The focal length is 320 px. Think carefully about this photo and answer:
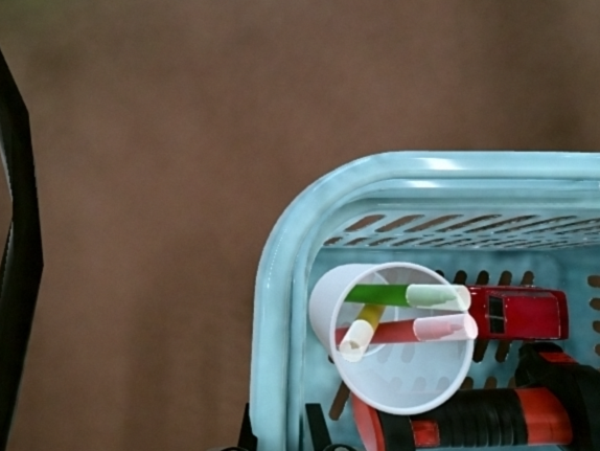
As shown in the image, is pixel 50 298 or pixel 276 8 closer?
pixel 50 298

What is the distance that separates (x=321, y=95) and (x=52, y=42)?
0.32 meters

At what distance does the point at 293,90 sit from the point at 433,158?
0.28m

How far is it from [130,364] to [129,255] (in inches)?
4.34

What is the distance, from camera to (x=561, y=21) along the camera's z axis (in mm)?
412

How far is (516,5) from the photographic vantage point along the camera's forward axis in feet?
1.34

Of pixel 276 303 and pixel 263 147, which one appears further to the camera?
pixel 263 147

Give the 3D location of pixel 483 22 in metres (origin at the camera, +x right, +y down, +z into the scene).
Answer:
(0.218, -0.245, 0.401)

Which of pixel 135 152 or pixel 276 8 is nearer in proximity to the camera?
pixel 135 152

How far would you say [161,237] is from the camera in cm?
33.3

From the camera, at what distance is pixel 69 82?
338mm

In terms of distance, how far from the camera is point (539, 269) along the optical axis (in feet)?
1.07

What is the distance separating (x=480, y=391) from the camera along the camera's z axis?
0.817 ft

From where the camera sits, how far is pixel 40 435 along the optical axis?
0.991ft

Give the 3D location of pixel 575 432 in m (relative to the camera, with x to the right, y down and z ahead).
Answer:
(0.176, 0.133, 0.228)

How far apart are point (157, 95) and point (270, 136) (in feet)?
0.45

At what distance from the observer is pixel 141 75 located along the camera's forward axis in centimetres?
34.8
